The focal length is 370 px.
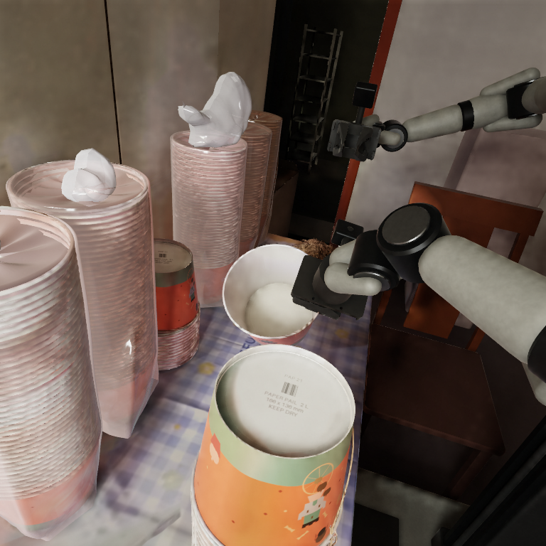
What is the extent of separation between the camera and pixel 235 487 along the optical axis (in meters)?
0.312

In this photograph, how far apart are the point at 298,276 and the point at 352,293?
0.105 metres

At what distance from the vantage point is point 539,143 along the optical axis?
173.1cm

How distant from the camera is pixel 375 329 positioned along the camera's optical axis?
1.483 m

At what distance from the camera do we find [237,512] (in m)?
0.322

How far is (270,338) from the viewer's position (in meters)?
0.562

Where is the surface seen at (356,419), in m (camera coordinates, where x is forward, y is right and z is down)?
(0.768, 0.172, 0.301)

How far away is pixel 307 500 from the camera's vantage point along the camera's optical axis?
1.021 feet

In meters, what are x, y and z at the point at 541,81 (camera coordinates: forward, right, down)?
(0.708, 0.510, -0.364)

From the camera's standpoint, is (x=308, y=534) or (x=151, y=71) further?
(x=151, y=71)

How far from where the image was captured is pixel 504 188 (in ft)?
6.114

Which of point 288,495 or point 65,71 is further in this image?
point 65,71

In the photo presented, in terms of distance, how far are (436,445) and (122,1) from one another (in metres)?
1.793

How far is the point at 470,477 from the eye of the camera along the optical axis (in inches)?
47.45

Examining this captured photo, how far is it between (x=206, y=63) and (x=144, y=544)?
100.7cm

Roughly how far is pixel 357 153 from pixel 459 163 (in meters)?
1.565

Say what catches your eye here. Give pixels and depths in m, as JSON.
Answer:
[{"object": "wooden chair", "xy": [452, 380], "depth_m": 1.303}, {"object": "paper bucket", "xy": [300, 453], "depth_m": 0.299}]

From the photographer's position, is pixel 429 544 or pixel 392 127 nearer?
pixel 392 127
